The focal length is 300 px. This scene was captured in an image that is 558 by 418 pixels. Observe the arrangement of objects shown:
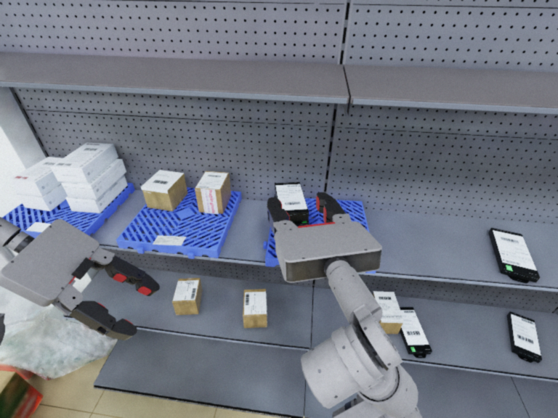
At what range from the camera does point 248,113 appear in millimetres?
890

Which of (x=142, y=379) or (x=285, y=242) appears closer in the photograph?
(x=285, y=242)

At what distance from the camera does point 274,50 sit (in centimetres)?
77.7

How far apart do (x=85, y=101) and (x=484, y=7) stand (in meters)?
1.097

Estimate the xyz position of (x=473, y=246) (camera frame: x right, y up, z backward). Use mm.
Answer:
(580, -112, -899)

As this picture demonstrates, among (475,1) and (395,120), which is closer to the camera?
(475,1)

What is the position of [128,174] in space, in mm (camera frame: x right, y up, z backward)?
(-541, 124, -1085)

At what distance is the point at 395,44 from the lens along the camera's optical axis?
0.736m

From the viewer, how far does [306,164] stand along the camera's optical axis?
970mm

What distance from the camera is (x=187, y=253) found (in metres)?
0.838

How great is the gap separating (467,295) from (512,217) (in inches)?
16.69

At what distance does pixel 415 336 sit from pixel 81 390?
5.473 feet

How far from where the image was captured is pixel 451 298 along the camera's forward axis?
1.279 meters

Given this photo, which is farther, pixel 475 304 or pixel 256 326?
pixel 475 304

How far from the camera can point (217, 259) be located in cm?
85.0

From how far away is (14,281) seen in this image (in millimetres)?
601

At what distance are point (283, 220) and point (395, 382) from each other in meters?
0.345
